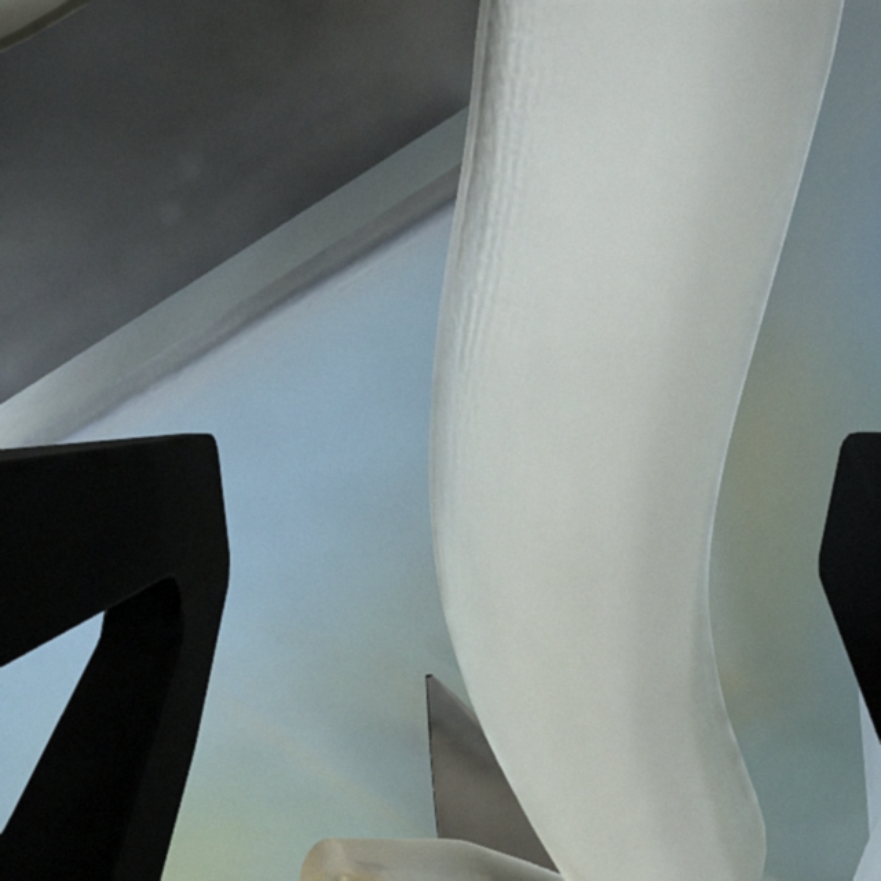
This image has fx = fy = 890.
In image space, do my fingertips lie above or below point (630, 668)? Above
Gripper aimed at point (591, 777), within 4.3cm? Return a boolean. False
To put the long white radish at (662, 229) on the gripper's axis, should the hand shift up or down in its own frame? Up
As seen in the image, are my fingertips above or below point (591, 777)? Above
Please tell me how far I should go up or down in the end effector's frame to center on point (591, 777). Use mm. 74mm down
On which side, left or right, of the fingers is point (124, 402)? Left
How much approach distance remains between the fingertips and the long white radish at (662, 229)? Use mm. Around 28mm
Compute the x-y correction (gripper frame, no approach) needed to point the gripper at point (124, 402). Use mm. 58mm left / 15mm down
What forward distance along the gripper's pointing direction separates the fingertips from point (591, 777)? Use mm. Around 42mm
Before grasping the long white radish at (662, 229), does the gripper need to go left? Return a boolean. False
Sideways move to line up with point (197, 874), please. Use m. 0.067m left
